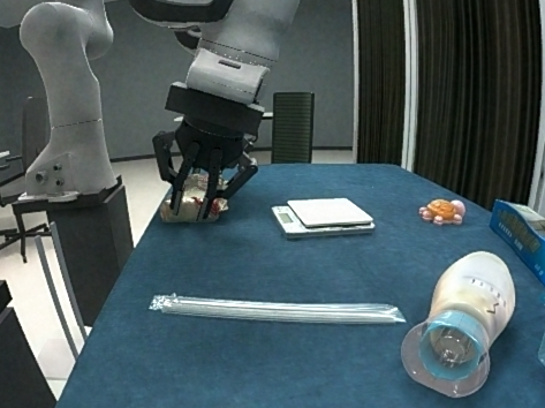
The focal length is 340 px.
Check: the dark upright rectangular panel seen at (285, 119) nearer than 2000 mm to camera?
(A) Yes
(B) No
A
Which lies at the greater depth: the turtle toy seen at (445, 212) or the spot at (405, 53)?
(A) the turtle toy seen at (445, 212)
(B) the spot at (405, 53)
B
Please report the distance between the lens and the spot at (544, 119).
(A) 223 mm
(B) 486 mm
B
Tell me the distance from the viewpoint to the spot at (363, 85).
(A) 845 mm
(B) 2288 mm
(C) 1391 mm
C
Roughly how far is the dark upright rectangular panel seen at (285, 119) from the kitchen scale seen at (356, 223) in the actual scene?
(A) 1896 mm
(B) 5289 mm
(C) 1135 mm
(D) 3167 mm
C
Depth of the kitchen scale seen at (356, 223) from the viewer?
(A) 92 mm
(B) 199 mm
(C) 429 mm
C
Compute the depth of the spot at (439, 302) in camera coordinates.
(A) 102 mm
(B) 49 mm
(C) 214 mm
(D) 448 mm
C
